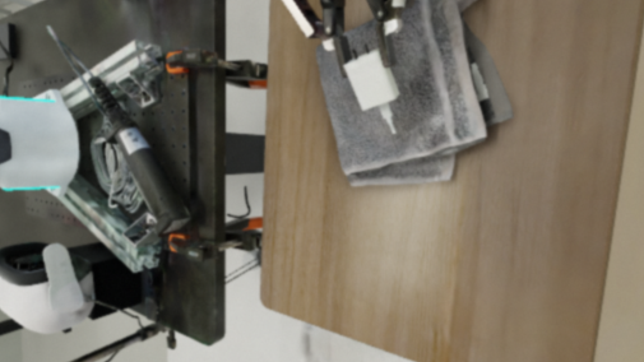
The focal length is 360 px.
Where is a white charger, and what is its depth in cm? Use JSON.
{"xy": [378, 80], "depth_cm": 33.9}
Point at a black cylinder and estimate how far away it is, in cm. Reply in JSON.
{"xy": [138, 153], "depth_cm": 51.9}
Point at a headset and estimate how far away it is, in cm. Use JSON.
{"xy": [26, 278], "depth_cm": 48.7}
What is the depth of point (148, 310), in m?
0.627
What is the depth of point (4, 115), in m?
0.548
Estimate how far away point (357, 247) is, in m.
0.459
